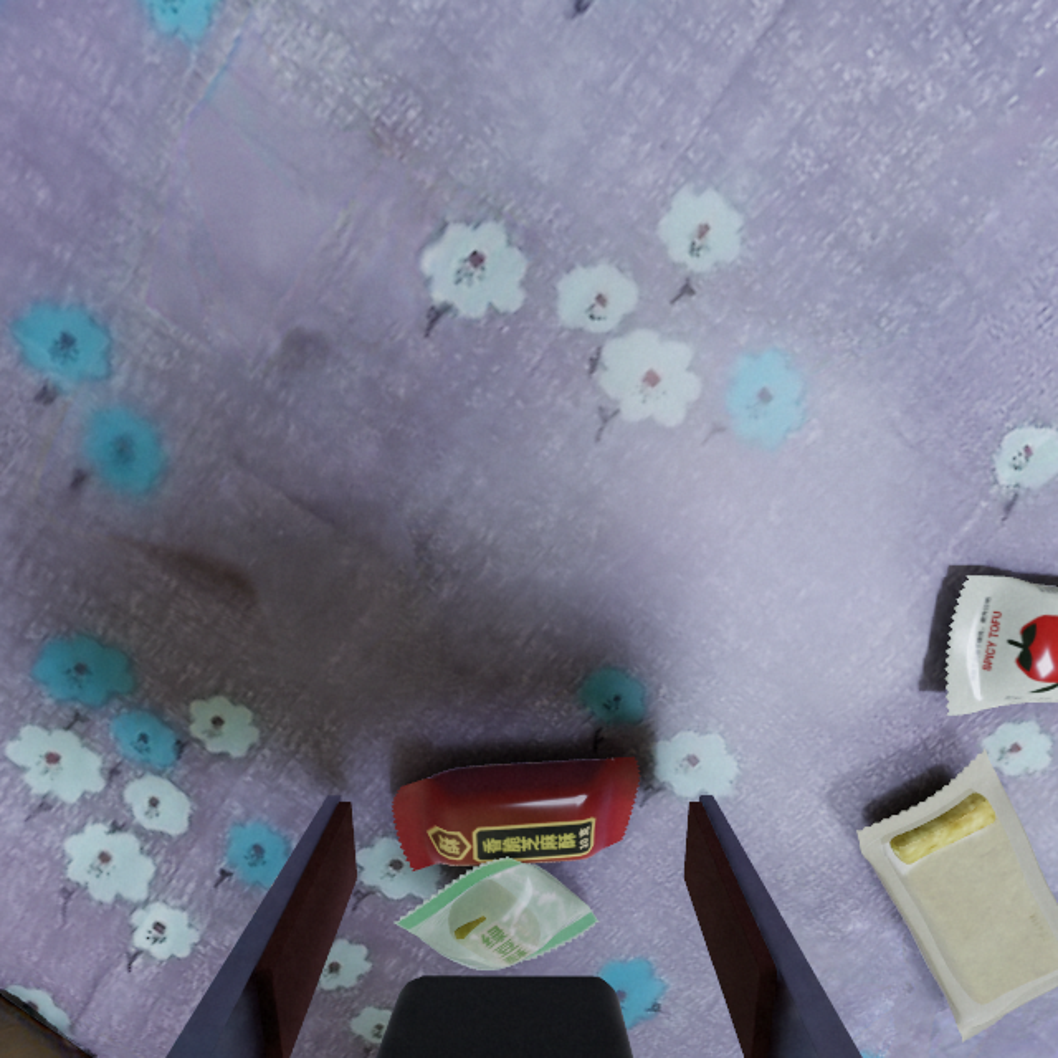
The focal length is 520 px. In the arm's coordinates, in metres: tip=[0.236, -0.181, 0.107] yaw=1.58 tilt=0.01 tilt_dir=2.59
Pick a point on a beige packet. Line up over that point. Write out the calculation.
Beige packet: pixel (1007, 924)
Spot straight below the gripper: (520, 817)
Gap right in the picture ≈ 0.140 m
Gap up in the picture ≈ -0.037 m
Picture right, in the arm's axes = (cos(yaw), sin(yaw)) = (cos(1.58), sin(1.58)) = (-0.009, 1.000)
Picture up, in the arm's axes = (-sin(yaw), cos(yaw)) = (-1.000, -0.009)
Move = gap right × picture right + gap up × picture up = 0.140 × (-0.009, 1.000) + (-0.037) × (-1.000, -0.009) = (0.036, 0.140) m
Target = tip + move = (0.236, -0.181) + (0.036, 0.140) = (0.272, -0.041) m
Distance to move = √(0.036² + 0.140²) = 0.145 m
Already lined up (within 0.02 m)? 0.145 ≥ 0.02, so no
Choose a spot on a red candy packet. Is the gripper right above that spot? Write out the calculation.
Red candy packet: pixel (562, 799)
Spot straight below the gripper: (520, 817)
Gap right in the picture ≈ 0.012 m
Gap up in the picture ≈ 0.004 m
Picture right, in the arm's axes = (cos(yaw), sin(yaw)) = (cos(1.58), sin(1.58)) = (-0.009, 1.000)
Picture up, in the arm's axes = (-sin(yaw), cos(yaw)) = (-1.000, -0.009)
Move = gap right × picture right + gap up × picture up = 0.012 × (-0.009, 1.000) + 0.004 × (-1.000, -0.009) = (-0.004, 0.012) m
Target = tip + move = (0.236, -0.181) + (-0.004, 0.012) = (0.232, -0.169) m
Distance to move = √((-0.004)² + 0.012²) = 0.013 m
Lined up (within 0.02 m)? 0.013 < 0.02, so yes
